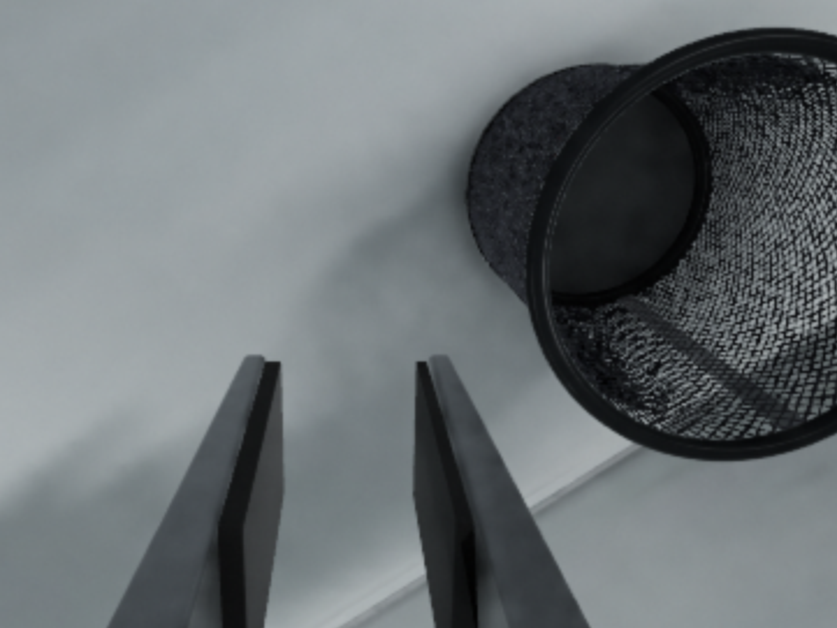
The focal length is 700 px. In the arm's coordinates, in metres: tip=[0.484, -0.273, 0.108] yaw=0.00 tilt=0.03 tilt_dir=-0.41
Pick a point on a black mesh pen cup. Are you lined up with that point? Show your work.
Black mesh pen cup: at (606, 195)
Spot straight below the gripper: (336, 268)
Offset right in the image ≈ 0.093 m
Offset up in the image ≈ 0.026 m
Image right, in the arm's axes = (cos(yaw), sin(yaw)) = (cos(0.00), sin(0.00)) = (1.000, 0.000)
Image up, in the arm's axes = (-sin(yaw), cos(yaw)) = (0.000, 1.000)
Move = offset right · image right + offset up · image up = 0.093 · (1.000, 0.000) + 0.026 · (0.000, 1.000) = (0.093, 0.026) m
Target = tip + move = (0.484, -0.273) + (0.093, 0.026) = (0.577, -0.247) m
Length of the move = √(0.093² + 0.026²) = 0.097 m
Lined up (within 0.02 m)? 0.097 ≥ 0.02, so no
